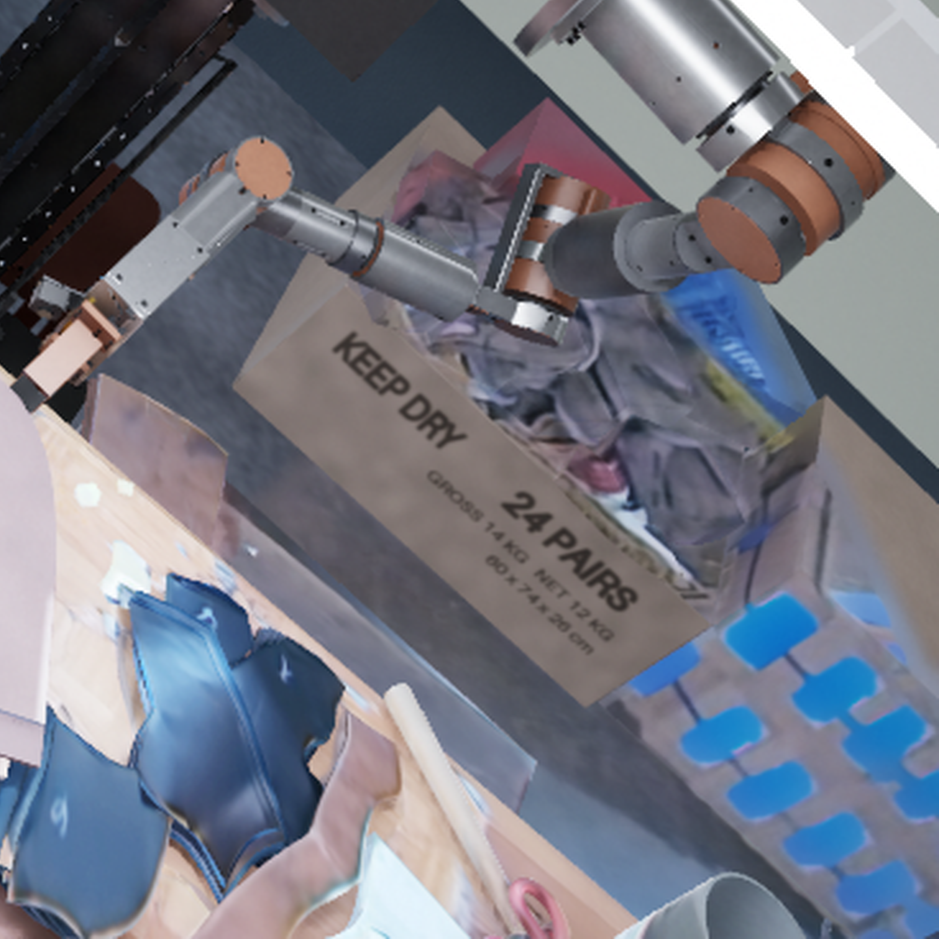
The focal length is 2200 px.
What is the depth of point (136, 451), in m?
2.222
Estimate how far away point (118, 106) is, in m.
2.048
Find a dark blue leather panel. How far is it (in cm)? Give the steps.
Position in the image: (218, 786)
Edges: (131, 601), (235, 861)
Apparent size = sqrt((235 - 131)^2 + (861 - 601)^2) = 280 px
Actual size ≈ 20.8 cm
Distance = focal length * actual size / apparent size = 2200 * 20.8 / 280 = 163.4 cm
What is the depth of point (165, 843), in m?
1.517
